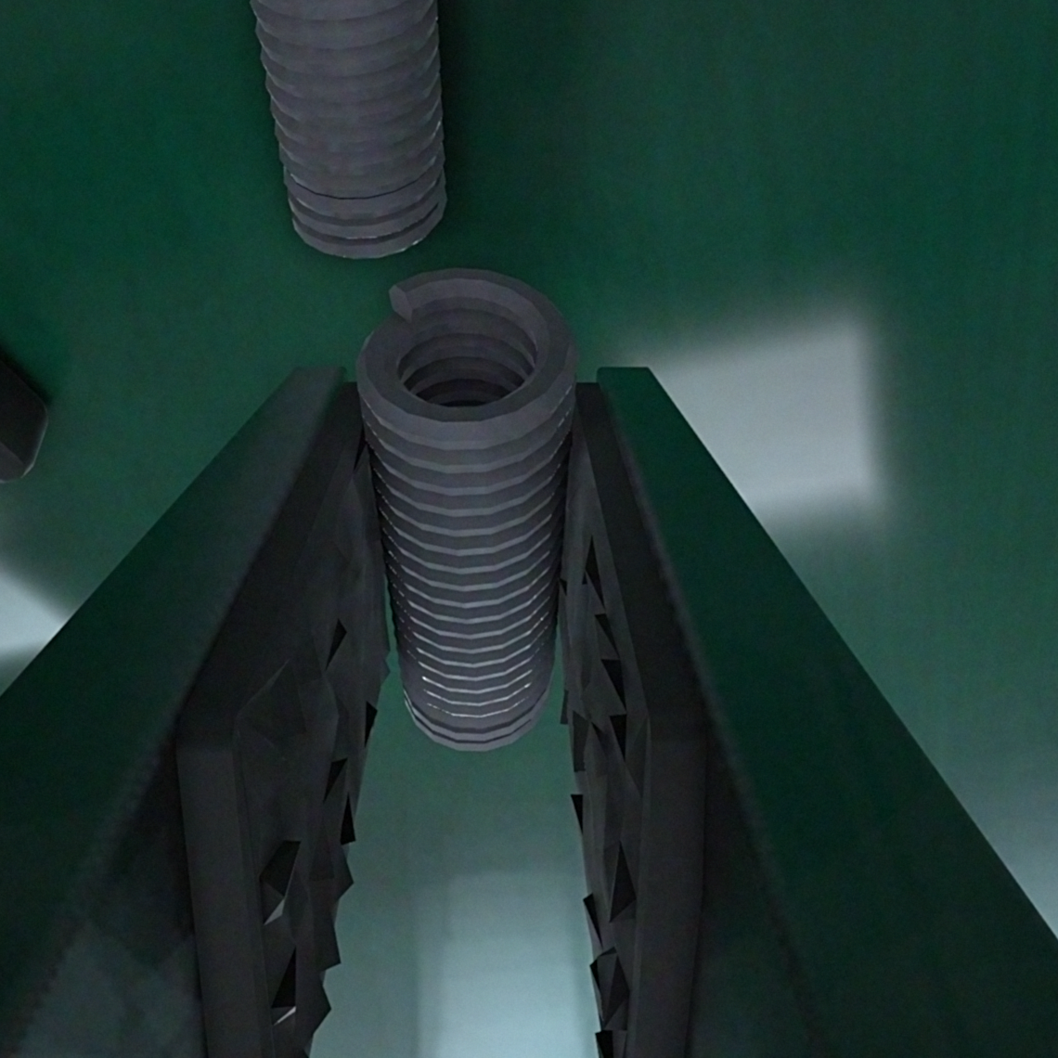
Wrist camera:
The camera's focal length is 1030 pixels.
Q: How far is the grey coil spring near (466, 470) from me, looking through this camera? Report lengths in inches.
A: 2.4 inches
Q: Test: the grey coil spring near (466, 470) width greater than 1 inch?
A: no
